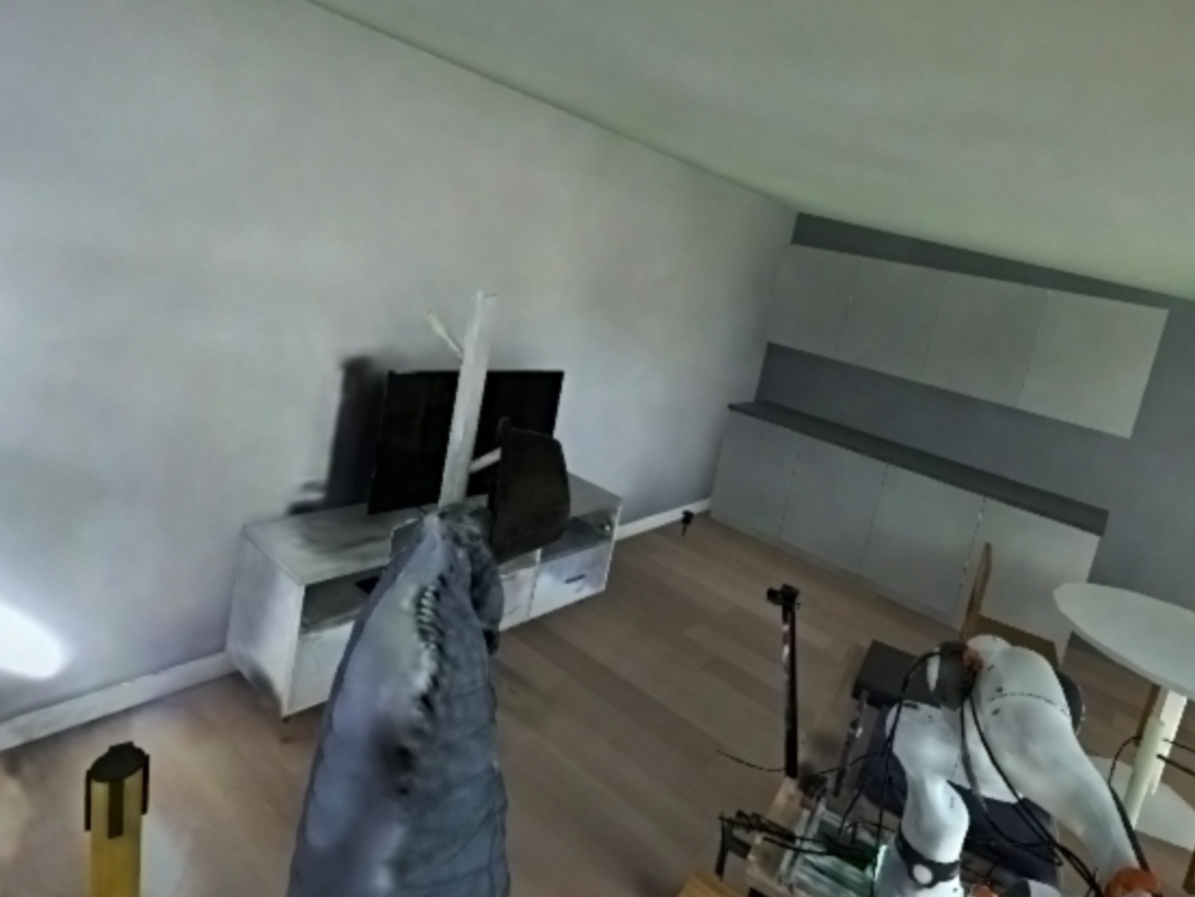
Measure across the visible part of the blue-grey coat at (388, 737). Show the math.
True size ≈ 26.2 cm
Endpoints: (320, 729), (496, 752)
Size in the image = √((496 − 320)² + (752 − 729)²) = 177 px
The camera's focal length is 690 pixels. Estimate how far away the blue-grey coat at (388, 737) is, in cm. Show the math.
Distance = focal length × true size ÷ size in the image = 690 × 26.2 ÷ 177 = 102.1 cm
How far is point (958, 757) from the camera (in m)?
1.257
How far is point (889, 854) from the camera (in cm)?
134.8
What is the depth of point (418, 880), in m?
0.937
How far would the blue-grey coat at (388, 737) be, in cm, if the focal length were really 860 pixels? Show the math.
Distance = focal length × true size ÷ size in the image = 860 × 26.2 ÷ 177 = 127.3 cm
